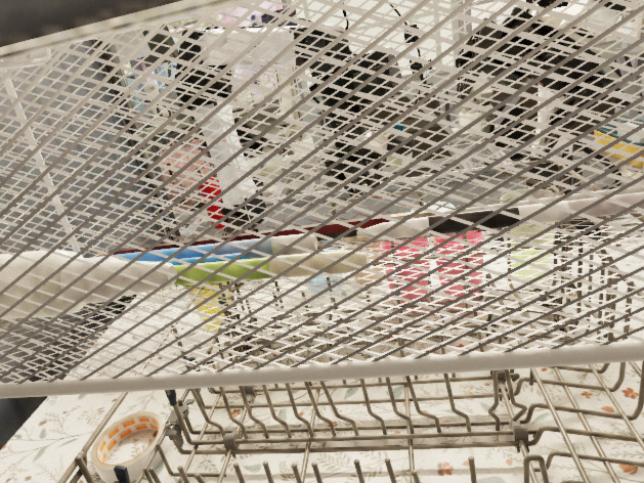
Based on this photo, what's the distance between the spot at (512, 443) and the spot at (438, 475)?
(A) 83 mm
(B) 129 mm
Answer: (A) 83 mm
please estimate depth for the spot at (168, 181)
(A) 101 mm
(B) 161 mm
(C) 40 mm
(D) 64 mm
Answer: (A) 101 mm
i need the depth for the spot at (489, 356)
(A) 110 mm
(B) 29 mm
(C) 215 mm
(D) 56 mm
Answer: (A) 110 mm
